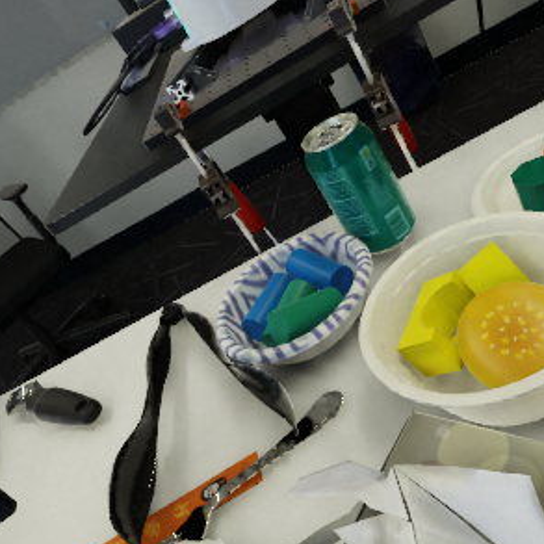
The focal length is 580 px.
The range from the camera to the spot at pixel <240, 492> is forty-two centimetres.
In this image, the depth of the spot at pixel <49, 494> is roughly fifty-four centimetres.
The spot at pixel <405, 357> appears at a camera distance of thirty-eight centimetres.
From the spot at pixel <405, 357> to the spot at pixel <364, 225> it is sixteen centimetres.
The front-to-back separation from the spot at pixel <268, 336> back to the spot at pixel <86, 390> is fifteen centimetres.
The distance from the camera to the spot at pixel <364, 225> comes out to fifty-one centimetres.
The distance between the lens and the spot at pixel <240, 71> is sixty-five centimetres.
